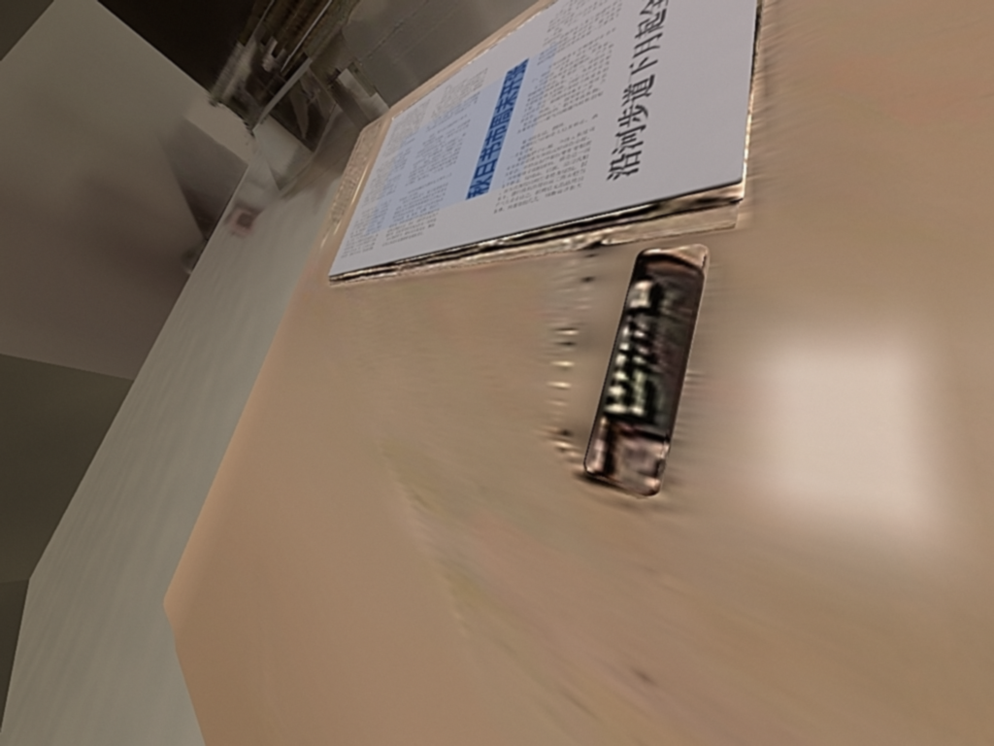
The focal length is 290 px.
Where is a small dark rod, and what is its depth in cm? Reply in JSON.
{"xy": [650, 341], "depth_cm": 9.1}
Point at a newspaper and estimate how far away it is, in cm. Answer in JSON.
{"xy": [470, 187], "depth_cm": 18.1}
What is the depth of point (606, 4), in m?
0.167
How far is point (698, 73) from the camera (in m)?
0.118
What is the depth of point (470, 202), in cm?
17.6
